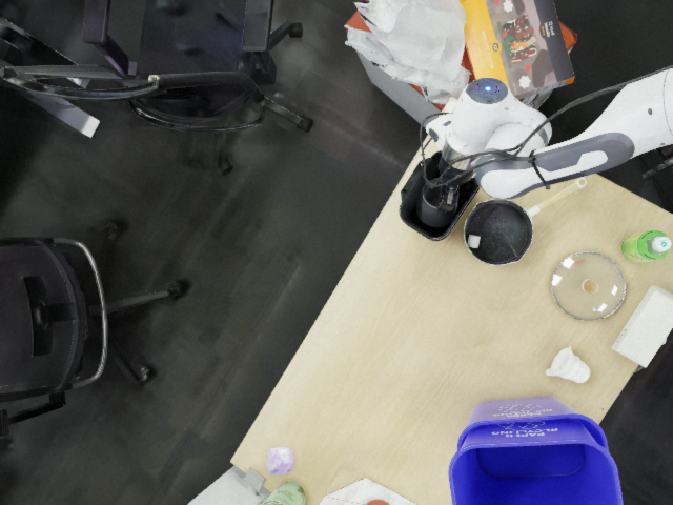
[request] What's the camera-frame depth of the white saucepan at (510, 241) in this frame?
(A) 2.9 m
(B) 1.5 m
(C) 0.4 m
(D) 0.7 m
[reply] (B)
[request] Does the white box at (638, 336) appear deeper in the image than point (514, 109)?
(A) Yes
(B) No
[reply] (A)
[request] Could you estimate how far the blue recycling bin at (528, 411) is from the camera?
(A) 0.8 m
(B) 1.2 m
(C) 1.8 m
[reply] (B)
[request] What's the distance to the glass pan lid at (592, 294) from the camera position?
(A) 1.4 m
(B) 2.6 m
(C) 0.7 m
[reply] (A)
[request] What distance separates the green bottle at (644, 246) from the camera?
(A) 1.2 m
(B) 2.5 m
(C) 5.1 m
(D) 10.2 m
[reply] (A)
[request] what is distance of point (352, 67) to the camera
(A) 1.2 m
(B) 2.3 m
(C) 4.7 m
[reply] (B)
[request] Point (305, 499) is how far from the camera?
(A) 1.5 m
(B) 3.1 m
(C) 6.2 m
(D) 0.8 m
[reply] (A)
